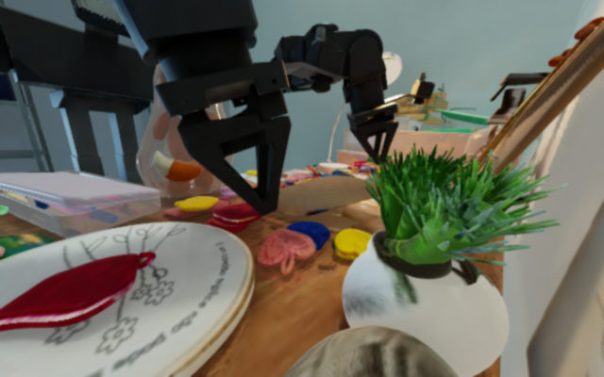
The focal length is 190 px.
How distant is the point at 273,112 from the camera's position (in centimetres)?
12.1

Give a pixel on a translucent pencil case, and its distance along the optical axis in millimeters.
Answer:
[74, 186], 189 millimeters

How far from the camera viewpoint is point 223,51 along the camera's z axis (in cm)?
10.7

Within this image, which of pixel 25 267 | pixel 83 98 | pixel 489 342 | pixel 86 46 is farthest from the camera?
pixel 83 98

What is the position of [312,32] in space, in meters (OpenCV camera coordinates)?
(0.016, -0.237, 0.287)

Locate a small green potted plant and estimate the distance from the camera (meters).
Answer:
(385, 281), 0.080 meters

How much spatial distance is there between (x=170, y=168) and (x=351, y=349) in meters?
0.271

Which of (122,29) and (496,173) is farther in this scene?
(122,29)

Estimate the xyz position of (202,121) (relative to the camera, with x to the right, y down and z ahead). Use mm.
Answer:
(-57, -38, 107)

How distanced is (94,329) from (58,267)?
0.070 meters

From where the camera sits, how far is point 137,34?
0.097 m

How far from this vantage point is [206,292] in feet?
0.355

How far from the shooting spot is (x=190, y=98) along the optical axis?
88 mm

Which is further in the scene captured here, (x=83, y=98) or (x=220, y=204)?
(x=83, y=98)

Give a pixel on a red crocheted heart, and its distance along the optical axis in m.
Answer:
[60,306], 0.083 m

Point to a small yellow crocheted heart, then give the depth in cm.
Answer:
(195, 204), 21.6 cm

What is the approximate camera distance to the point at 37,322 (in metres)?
0.077

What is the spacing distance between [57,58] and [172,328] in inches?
24.09

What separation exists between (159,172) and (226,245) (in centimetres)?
16.5

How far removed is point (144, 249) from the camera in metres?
0.142

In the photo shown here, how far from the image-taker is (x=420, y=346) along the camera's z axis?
0.182ft
